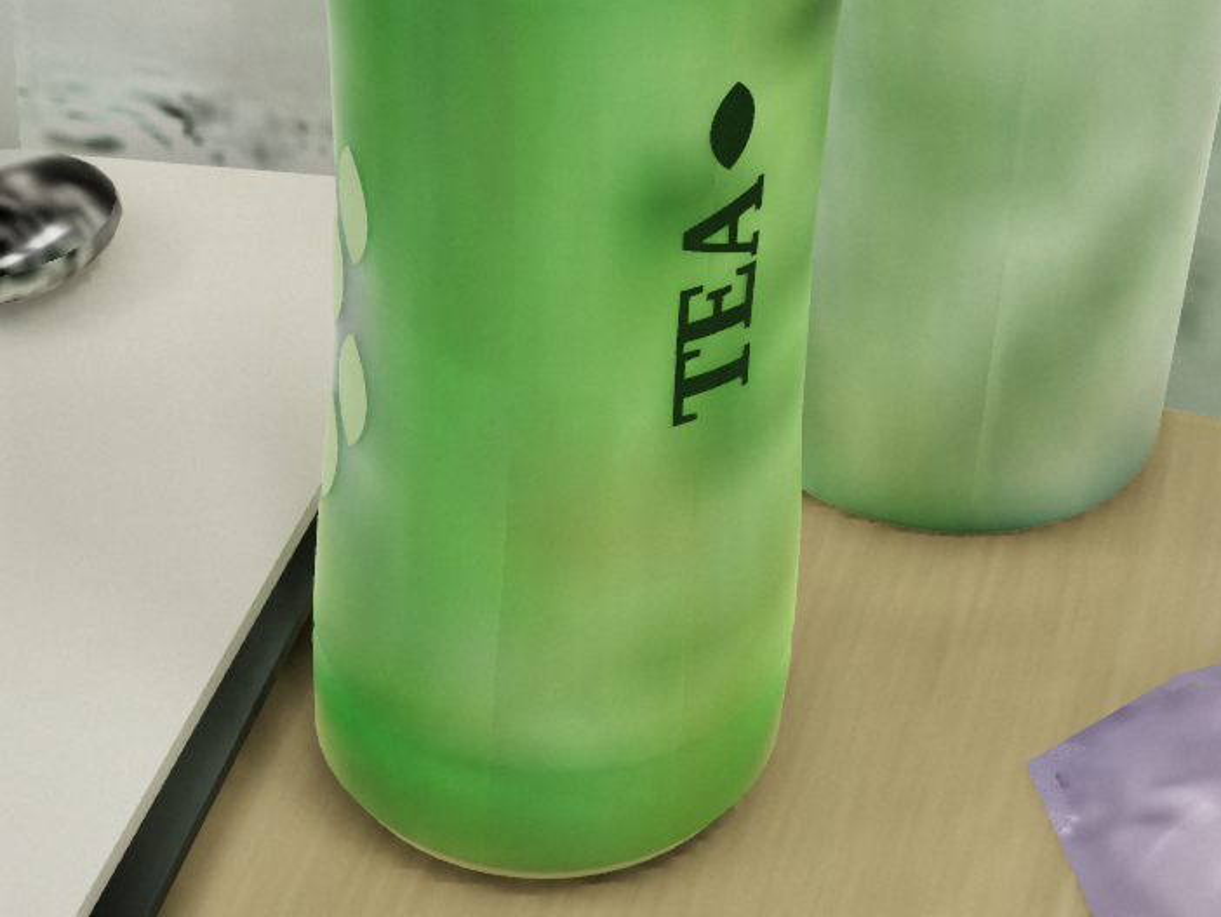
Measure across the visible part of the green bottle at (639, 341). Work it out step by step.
True span ≈ 6.0 cm
Edges: (333, 341), (806, 341)
Span in the image = 806 - 333 = 473 px
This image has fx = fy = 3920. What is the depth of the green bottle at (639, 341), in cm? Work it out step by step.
Depth = focal length * true span / span in the image = 3920 * 6.0 / 473 = 49.7 cm
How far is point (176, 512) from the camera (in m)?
0.575
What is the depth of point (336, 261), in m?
0.493
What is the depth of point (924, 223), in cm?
56.5
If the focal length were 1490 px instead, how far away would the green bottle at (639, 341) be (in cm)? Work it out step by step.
Depth = focal length * true span / span in the image = 1490 * 6.0 / 473 = 18.9 cm
